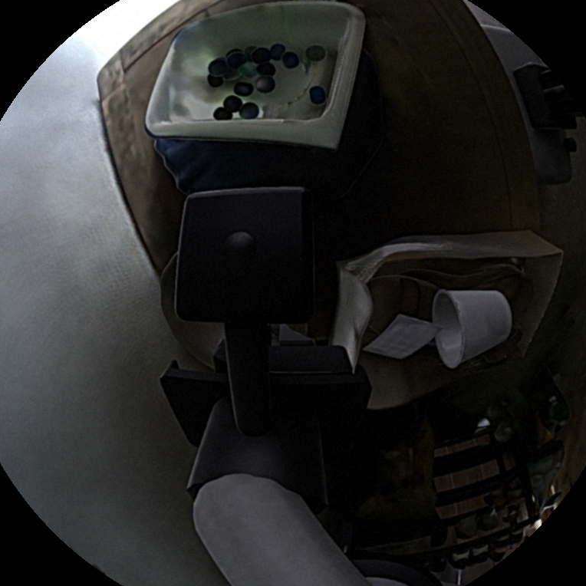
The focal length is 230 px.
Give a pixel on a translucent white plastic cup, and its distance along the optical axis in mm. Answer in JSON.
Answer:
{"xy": [474, 320], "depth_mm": 174}

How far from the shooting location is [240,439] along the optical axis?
73mm

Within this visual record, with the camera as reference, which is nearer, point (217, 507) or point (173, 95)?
point (217, 507)

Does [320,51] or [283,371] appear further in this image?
[320,51]

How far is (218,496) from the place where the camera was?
0.048 metres

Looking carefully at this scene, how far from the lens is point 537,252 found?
0.157 m

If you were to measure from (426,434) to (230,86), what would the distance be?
1250mm

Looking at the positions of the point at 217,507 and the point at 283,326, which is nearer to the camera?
the point at 217,507

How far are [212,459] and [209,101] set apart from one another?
0.335 m

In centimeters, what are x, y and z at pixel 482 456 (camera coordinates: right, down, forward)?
(111.1, 96.6, 81.0)

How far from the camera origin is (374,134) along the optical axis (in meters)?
0.200

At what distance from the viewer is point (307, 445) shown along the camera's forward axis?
0.079 m

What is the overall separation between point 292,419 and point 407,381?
276 mm

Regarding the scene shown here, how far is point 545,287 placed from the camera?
176 millimetres

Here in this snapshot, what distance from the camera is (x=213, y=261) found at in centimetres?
6.3

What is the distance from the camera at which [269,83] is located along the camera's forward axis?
0.587 feet

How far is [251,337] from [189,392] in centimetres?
6.1

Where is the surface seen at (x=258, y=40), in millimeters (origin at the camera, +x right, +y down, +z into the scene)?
(-37, -274, 145)
